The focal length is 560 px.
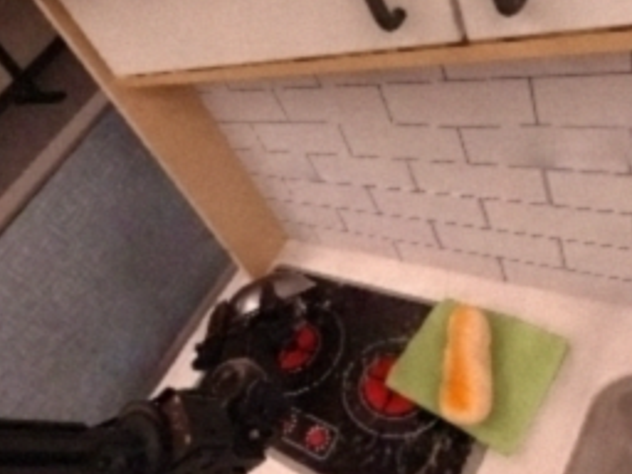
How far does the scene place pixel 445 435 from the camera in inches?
18.30

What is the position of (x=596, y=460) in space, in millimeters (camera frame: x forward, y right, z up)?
(430, 181, -153)

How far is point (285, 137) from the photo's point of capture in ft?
1.711

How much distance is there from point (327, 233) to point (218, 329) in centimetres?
21.1

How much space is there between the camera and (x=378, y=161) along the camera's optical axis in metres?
0.489

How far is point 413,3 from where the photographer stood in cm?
27.8

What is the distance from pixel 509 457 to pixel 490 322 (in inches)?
4.38

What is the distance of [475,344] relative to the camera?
473 mm

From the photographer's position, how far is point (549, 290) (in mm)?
523

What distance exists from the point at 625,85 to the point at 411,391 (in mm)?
270

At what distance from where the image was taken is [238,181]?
59.6 centimetres

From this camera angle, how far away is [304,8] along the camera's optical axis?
30.8 centimetres

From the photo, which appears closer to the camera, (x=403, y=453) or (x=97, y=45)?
(x=97, y=45)

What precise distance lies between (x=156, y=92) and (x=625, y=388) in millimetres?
433

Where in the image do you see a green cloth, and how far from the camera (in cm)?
(512, 398), 46.4 cm

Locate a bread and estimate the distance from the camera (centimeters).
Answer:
(460, 393), 44.8 centimeters

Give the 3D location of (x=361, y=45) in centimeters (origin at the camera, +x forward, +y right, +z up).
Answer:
(31.1, 1.9, 10.1)
